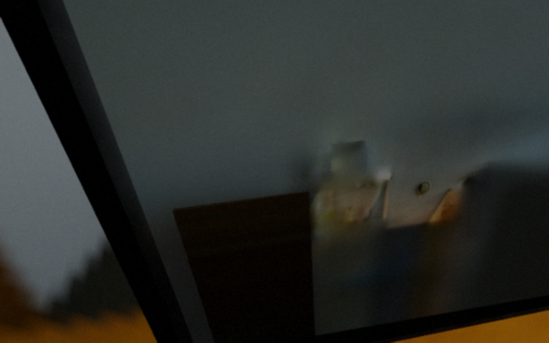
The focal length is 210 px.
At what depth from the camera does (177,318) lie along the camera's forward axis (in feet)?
3.448

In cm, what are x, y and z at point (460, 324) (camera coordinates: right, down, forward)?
(113.2, 93.4, 128.1)

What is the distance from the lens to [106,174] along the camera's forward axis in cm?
70.9

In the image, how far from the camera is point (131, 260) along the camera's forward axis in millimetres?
841

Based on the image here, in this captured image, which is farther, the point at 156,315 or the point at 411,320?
the point at 411,320

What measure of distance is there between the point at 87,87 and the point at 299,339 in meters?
1.614

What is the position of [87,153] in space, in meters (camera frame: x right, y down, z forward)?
(-0.606, -0.057, 0.679)

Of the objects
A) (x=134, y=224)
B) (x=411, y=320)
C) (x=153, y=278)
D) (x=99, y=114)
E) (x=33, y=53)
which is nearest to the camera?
(x=33, y=53)

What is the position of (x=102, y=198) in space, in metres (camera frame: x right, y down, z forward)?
(-0.603, 0.095, 0.737)

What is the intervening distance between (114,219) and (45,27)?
59.8 cm

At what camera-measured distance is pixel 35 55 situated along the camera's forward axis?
0.573 meters

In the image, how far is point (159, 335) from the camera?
3.313ft

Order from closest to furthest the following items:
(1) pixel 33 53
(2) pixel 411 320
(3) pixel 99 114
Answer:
(1) pixel 33 53, (3) pixel 99 114, (2) pixel 411 320

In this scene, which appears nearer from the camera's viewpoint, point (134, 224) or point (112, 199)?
point (112, 199)

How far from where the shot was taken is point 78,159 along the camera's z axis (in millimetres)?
681

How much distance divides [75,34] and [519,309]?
2596 millimetres

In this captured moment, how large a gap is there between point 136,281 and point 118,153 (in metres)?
0.541

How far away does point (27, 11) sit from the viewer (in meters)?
0.539

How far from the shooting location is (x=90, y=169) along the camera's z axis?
69.7 cm

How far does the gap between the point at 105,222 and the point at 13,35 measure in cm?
59.1

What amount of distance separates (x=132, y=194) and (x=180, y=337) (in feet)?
2.588

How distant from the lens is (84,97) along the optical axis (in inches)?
25.55

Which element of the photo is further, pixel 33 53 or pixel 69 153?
pixel 69 153
